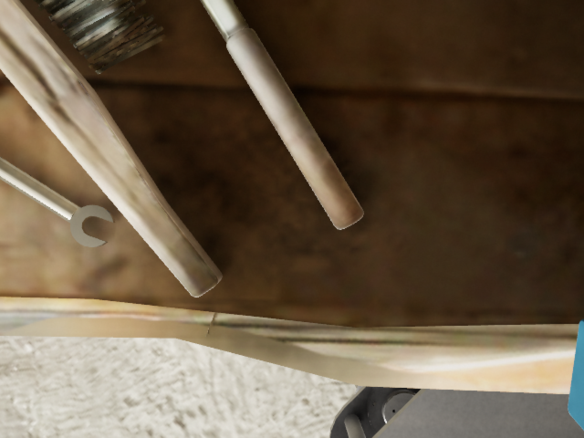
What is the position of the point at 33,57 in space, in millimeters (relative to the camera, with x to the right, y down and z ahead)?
(-119, -74, 251)

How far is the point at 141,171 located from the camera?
262mm

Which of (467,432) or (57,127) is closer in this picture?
(57,127)

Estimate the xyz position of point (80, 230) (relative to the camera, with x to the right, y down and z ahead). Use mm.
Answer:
(-104, 6, 270)

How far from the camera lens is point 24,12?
256 mm

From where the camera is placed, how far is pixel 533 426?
60.1 centimetres

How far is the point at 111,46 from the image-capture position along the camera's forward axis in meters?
0.255

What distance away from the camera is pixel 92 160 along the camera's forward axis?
9.92 inches

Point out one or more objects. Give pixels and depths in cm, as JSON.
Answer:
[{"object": "wooden wire brush", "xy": [120, 182], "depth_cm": 25.2}, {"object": "silver combination wrench", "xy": [5, 173], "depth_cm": 26.7}, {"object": "small round brush", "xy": [290, 109], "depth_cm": 26.2}]

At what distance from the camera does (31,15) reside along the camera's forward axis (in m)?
0.272

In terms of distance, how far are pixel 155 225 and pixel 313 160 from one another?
0.080 meters

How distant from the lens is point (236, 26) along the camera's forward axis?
0.864ft

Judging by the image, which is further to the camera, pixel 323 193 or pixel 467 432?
pixel 467 432

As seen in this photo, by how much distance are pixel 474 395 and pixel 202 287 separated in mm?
449

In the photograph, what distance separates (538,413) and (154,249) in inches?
20.38

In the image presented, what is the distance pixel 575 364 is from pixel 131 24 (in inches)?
9.22

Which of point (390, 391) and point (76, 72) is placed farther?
point (390, 391)

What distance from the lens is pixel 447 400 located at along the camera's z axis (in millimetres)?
598
